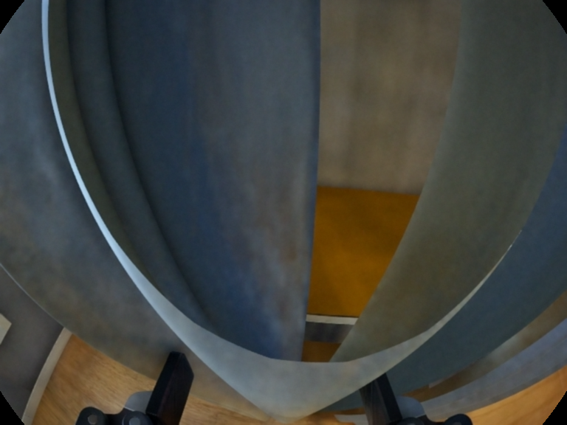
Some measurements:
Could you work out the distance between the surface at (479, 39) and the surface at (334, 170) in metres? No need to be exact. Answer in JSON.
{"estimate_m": 0.88}
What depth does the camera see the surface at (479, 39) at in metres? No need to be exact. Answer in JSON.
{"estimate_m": 0.03}
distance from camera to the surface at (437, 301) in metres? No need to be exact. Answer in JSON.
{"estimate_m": 0.03}
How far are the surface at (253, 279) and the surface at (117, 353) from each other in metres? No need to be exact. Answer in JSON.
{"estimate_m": 0.08}
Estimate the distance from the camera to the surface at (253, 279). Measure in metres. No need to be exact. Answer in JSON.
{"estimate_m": 0.12}
